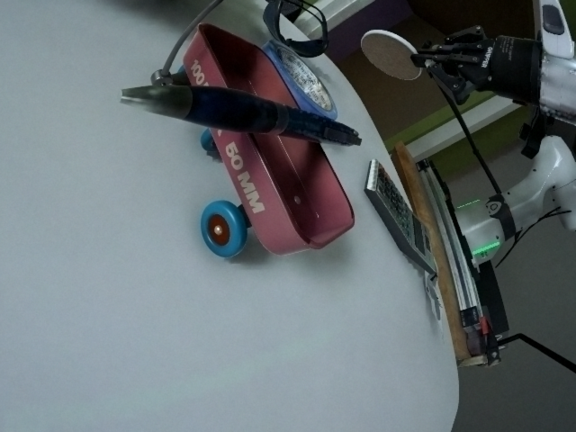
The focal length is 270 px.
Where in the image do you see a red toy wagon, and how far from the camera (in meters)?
(290, 220), 0.075 meters

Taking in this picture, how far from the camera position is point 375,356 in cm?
16.1

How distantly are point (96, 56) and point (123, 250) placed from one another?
95 millimetres

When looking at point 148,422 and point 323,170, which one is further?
point 323,170

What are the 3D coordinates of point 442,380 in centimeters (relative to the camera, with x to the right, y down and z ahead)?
(19.9, 21.2, 26.1)

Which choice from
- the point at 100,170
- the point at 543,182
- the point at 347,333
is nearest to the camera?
the point at 100,170

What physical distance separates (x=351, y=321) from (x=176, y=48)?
0.552 feet

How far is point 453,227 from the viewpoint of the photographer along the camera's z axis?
565 millimetres

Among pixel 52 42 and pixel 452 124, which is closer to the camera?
pixel 52 42

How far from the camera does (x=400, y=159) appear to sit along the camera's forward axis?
721 millimetres

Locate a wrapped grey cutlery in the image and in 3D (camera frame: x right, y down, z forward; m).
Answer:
[436,311], at (0.180, 0.116, 0.276)

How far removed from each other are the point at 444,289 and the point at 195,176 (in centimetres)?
51.2

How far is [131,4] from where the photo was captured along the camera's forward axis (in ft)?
0.39

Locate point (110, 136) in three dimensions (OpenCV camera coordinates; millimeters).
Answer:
(-68, -30, 84)

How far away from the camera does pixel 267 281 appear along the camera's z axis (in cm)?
11.8

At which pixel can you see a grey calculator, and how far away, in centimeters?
(382, 193), 28.1 centimeters

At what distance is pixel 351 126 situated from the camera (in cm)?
37.6

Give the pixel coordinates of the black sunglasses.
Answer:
[309, 48]

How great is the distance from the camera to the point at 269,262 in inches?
4.90

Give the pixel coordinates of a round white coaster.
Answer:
(378, 41)

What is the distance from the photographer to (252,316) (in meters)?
0.10

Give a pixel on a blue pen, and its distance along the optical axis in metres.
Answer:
[266,121], 0.070 metres

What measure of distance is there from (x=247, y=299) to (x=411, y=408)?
0.19 meters
